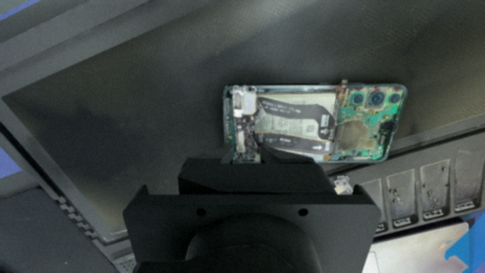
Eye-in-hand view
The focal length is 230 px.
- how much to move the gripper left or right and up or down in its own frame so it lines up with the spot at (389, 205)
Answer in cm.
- 14.2 cm to the right, then 6.3 cm down
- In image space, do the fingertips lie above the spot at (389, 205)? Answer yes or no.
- yes
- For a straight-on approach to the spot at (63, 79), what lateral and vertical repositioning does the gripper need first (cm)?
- 14.2 cm to the left, then 5.9 cm up
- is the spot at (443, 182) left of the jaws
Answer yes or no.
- no
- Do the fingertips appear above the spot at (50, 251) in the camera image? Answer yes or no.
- yes
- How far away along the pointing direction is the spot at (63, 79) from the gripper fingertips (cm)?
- 0.8 cm
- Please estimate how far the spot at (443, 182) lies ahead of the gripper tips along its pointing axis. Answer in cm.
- 0.8 cm
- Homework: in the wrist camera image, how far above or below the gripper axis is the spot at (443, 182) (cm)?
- 3.7 cm down
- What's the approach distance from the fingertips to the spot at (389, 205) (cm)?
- 0.6 cm
